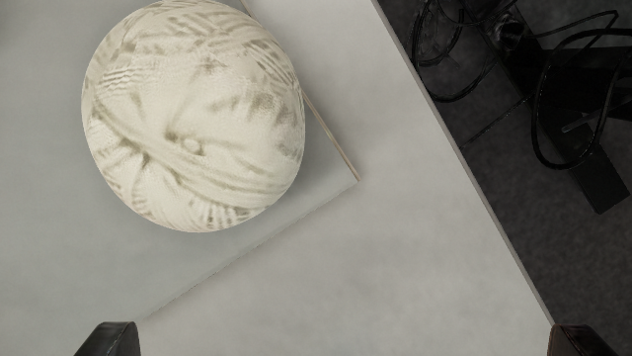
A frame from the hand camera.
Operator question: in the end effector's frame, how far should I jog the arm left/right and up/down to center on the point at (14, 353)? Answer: 15.7 cm left, then 8.5 cm down.
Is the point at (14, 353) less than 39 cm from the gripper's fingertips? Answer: Yep.
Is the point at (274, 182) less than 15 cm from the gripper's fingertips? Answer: Yep.
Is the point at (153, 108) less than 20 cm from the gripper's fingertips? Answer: Yep.
